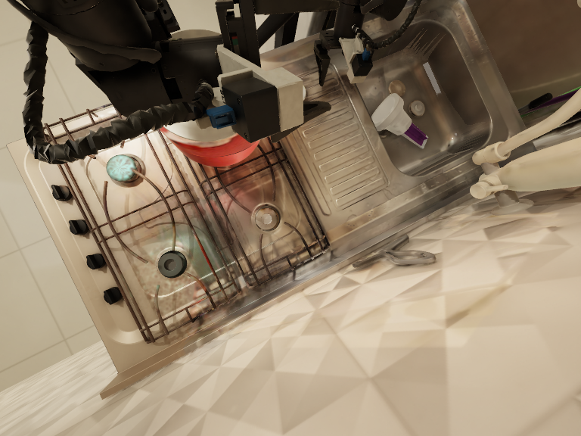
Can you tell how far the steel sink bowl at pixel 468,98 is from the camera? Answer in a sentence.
The distance between the lens and the steel sink bowl at pixel 468,98 is 673 mm.
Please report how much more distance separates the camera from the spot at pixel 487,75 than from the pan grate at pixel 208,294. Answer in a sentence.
Seen from the camera, the spot at pixel 487,75 lies further off than the pan grate at pixel 208,294 by about 176 mm.
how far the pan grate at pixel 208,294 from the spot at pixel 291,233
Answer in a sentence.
The distance of the pan grate at pixel 208,294 from the spot at pixel 291,233 is about 225 mm.
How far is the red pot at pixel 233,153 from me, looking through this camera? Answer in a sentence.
The red pot at pixel 233,153 sits 414 mm from the camera.
